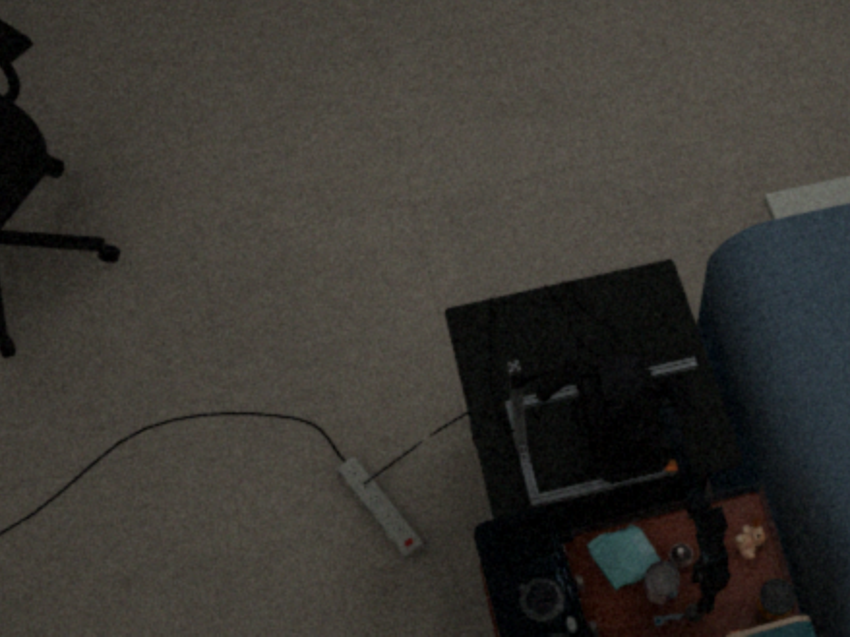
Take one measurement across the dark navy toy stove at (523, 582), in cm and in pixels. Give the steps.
Actual size ≈ 15.6 cm
Opposite edges: (487, 591), (570, 571)
Apparent size = √((570 - 487)² + (591 - 571)²) = 85 px
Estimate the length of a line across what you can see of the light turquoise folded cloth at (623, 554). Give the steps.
Actual size ≈ 11.1 cm
Opposite edges: (600, 570), (648, 538)
Apparent size = √((648 - 600)² + (570 - 538)²) = 58 px
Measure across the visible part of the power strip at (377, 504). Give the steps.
Actual size ≈ 30.3 cm
Opposite edges: (344, 462), (416, 553)
Apparent size = √((416 - 344)² + (553 - 462)²) = 116 px
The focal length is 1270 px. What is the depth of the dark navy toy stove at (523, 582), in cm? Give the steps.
Depth = focal length × actual size / apparent size = 1270 × 15.6 / 85 = 233.1 cm
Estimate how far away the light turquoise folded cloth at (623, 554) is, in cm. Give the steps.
Depth = focal length × actual size / apparent size = 1270 × 11.1 / 58 = 243.1 cm
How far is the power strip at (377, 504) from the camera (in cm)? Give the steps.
Depth = focal length × actual size / apparent size = 1270 × 30.3 / 116 = 331.7 cm
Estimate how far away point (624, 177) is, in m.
3.699
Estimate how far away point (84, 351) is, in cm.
340.2
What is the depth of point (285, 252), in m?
3.564
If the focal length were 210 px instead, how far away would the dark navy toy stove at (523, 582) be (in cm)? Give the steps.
Depth = focal length × actual size / apparent size = 210 × 15.6 / 85 = 38.5 cm
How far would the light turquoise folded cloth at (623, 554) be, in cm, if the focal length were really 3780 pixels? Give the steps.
Depth = focal length × actual size / apparent size = 3780 × 11.1 / 58 = 723.4 cm
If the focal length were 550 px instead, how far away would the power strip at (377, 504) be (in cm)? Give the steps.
Depth = focal length × actual size / apparent size = 550 × 30.3 / 116 = 143.7 cm
